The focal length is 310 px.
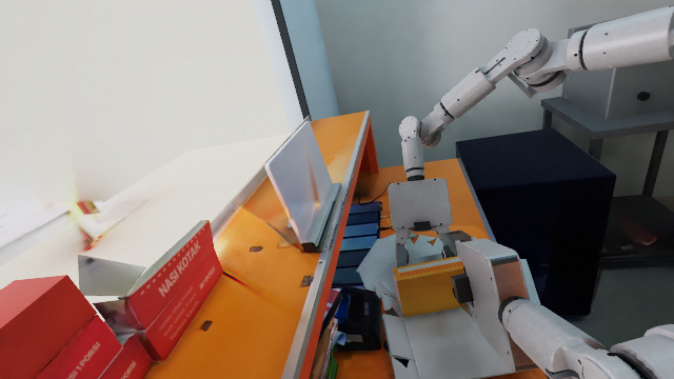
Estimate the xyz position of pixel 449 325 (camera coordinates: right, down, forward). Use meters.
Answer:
(0.257, 0.313, 0.718)

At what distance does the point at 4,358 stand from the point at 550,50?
1.03 m

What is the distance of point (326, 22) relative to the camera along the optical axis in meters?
2.01

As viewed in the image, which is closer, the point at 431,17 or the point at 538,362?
the point at 538,362

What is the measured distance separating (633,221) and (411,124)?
1.94 metres

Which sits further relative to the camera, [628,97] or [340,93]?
[340,93]

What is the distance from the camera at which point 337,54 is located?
82.24 inches

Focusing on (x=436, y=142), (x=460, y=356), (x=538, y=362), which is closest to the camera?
(x=538, y=362)

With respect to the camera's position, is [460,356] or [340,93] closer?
[460,356]

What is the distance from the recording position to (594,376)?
0.793 feet

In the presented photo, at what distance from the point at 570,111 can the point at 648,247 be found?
87.2 centimetres

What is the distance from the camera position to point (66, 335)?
0.34m

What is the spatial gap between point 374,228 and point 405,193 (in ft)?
1.07

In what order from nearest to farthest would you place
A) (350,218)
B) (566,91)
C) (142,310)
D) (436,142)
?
(142,310) < (436,142) < (350,218) < (566,91)

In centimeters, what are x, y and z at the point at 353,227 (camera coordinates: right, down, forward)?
(6.1, 14.3, 116.8)

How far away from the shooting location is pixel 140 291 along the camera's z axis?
40.4cm

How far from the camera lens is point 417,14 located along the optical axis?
6.232 ft

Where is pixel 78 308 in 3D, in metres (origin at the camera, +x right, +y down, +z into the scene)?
(-0.291, 0.134, 0.352)

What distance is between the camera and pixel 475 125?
215.6 cm

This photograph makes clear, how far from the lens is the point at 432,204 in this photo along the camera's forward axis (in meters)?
0.81

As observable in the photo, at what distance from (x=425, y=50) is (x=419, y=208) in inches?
60.44

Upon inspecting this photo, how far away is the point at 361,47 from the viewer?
2.04 metres

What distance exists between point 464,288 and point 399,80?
6.017 feet
